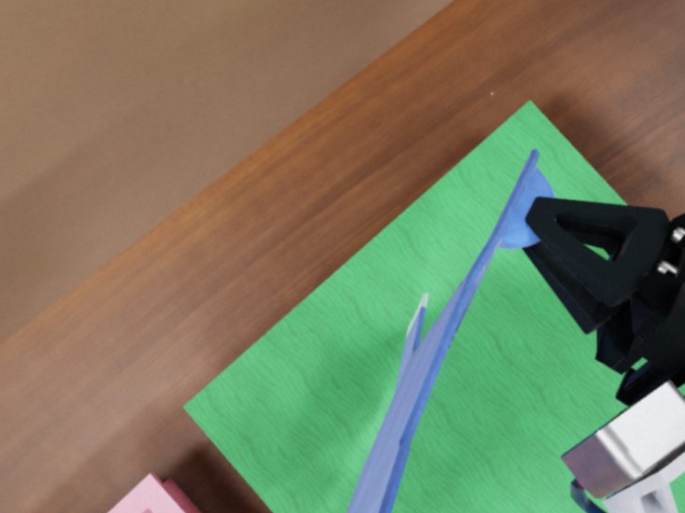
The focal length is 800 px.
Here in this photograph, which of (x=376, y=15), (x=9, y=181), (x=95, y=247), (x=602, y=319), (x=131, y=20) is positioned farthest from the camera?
(x=95, y=247)

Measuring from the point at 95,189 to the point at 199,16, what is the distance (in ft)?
0.664

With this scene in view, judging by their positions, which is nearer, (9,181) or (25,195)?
(9,181)

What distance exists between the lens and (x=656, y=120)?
2.748 ft

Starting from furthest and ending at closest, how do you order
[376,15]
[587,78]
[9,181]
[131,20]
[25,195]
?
[587,78]
[376,15]
[25,195]
[9,181]
[131,20]

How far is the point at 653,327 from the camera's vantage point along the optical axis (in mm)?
323

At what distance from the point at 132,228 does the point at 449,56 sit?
37.5 centimetres

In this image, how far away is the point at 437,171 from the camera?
0.844 metres

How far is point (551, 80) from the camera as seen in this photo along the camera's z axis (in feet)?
2.774

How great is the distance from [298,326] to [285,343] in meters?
0.020

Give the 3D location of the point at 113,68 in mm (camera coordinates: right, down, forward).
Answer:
(-139, -114, 490)

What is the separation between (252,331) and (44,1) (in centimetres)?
49.9

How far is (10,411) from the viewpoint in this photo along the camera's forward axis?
84.6cm

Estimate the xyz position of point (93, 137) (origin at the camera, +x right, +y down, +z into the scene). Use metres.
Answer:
(-0.171, -0.082, 0.557)

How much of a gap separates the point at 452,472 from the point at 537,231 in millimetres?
450

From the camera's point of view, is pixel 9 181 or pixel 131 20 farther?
pixel 9 181

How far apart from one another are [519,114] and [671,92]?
19.4 centimetres

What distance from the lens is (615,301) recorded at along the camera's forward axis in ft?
1.104

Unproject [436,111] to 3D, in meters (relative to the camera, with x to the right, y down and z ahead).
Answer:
(0.100, -0.154, 0.849)

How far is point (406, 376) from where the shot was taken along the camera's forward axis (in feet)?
1.914

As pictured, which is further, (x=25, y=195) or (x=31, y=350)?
(x=31, y=350)

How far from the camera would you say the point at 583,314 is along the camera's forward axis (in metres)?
0.353

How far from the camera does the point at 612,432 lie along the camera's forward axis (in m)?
0.290
